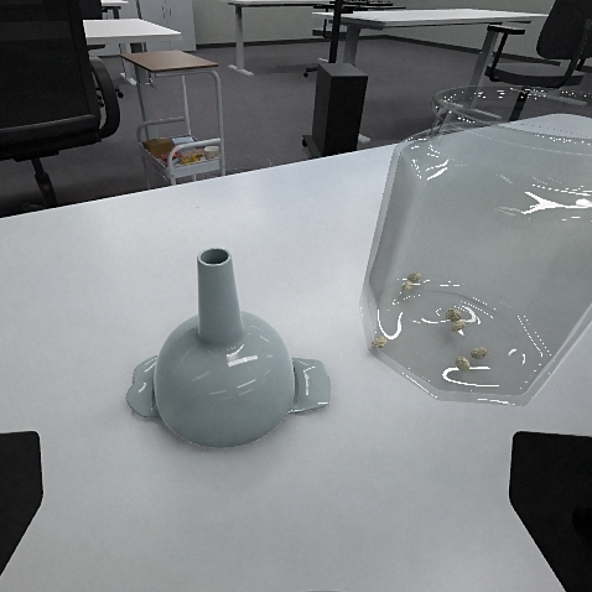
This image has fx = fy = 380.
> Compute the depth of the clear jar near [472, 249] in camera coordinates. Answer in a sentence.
The camera is 16.5 centimetres from the clear jar near [472, 249].
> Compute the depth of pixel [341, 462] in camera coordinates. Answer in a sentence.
The camera is 18.4 centimetres from pixel [341, 462].
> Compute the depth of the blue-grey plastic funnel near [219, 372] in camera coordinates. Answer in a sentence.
The camera is 17.3 centimetres from the blue-grey plastic funnel near [219, 372].
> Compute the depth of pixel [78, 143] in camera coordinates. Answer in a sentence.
The camera is 127.1 centimetres from pixel [78, 143].
